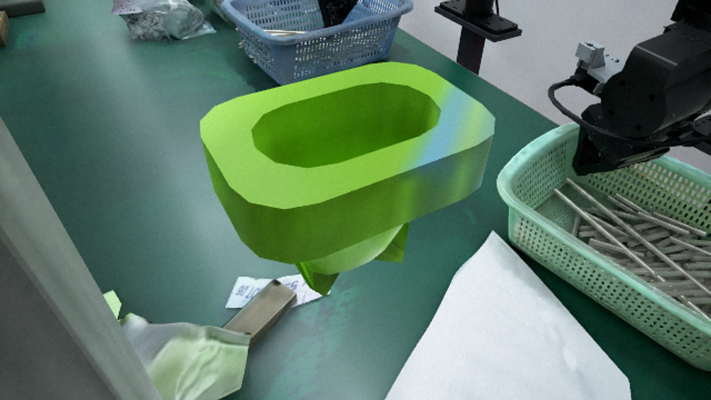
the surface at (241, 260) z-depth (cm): 52.4
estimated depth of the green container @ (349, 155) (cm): 20.2
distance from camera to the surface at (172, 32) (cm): 95.2
